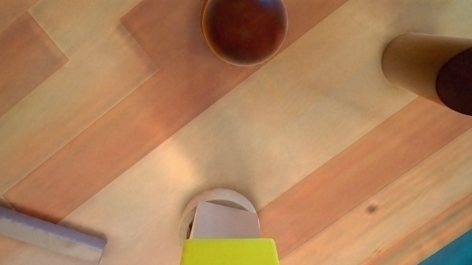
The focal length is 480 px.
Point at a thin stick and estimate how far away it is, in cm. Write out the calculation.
Pixel: (15, 229)
Endpoints: (45, 248), (53, 223)
Apparent size = sqrt((53 - 45)**2 + (248 - 223)**2) = 26 px
True size ~ 1.3 cm
Distance from the camera = focal length * true size / apparent size = 480 * 1.3 / 26 = 24.0 cm
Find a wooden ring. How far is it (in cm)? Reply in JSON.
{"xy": [235, 202], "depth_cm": 23.5}
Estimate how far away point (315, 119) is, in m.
0.242
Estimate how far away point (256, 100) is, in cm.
23.9
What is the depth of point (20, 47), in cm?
23.1
